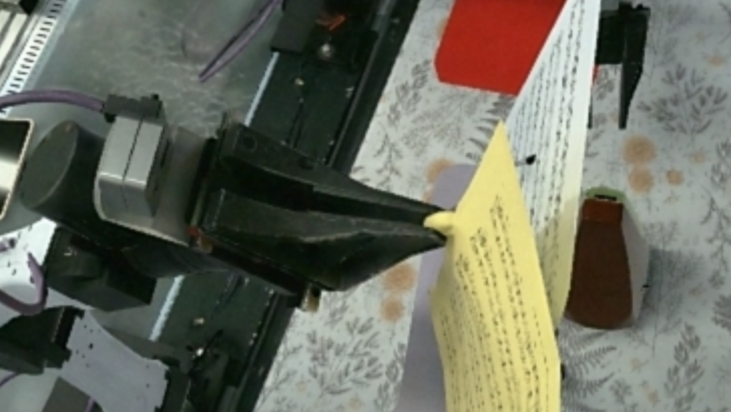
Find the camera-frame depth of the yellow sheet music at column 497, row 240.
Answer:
0.494 metres.
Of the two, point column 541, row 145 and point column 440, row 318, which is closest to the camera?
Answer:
Point column 541, row 145.
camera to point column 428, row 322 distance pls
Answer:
0.760 metres.
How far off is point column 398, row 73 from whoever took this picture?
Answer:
1.428 metres.
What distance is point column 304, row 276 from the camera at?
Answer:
0.597 metres.
